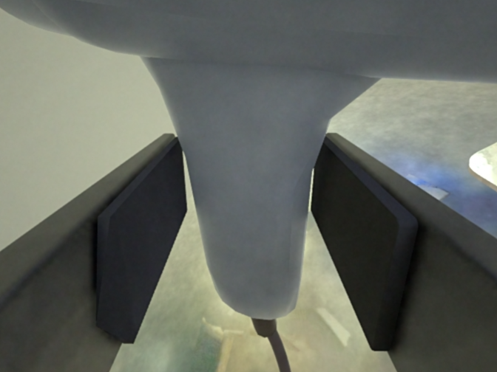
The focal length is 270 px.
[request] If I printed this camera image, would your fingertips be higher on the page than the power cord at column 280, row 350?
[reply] yes
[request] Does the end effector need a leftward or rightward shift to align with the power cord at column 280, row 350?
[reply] right
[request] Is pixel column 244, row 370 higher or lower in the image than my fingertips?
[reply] lower
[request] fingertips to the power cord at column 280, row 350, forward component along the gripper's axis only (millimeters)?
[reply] 14
